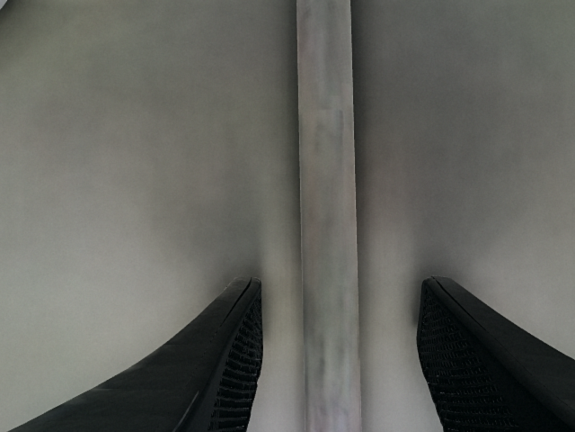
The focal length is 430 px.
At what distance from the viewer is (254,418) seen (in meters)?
0.113

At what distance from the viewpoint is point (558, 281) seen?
11.8 cm

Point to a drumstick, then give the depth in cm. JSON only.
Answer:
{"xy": [325, 122], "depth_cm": 10.3}

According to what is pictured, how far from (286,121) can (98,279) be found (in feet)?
0.212

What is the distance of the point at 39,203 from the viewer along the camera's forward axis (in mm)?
114

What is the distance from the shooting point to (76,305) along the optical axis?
0.370ft

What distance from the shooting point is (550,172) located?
119 millimetres

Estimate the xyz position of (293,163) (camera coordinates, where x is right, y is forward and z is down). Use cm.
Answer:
(0.2, 11.7, -1.4)

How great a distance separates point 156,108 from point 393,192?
0.068 m

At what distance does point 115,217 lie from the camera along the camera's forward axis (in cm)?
11.4

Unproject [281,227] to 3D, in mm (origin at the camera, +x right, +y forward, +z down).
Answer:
(-1, 116, 3)

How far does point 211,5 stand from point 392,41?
0.051m

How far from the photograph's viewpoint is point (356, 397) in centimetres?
10.2

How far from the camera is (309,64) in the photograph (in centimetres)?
10.5

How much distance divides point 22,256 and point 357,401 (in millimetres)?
92
